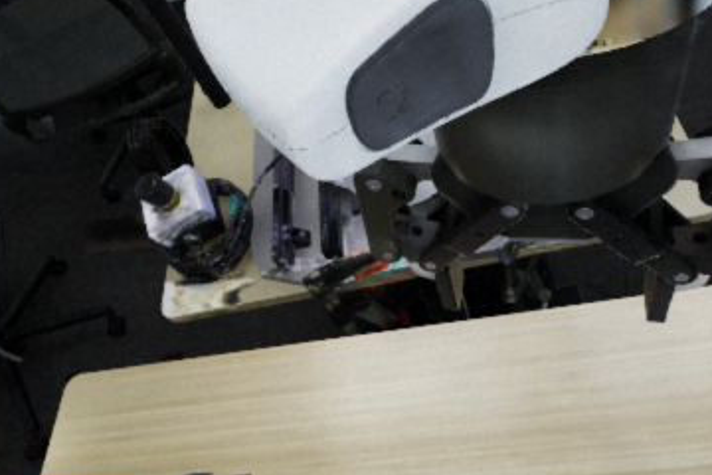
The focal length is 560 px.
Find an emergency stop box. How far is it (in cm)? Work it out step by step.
Location: (173, 206)
Edge pixels: (170, 172), (193, 253)
Size in the image = √((193 − 170)² + (253 − 172)²) = 84 px
True size ≈ 10.8 cm
Distance from the camera = focal length × true size / size in the image = 560 × 10.8 / 84 = 72.0 cm
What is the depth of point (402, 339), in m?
0.613
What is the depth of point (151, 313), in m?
1.768
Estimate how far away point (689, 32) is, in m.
0.136
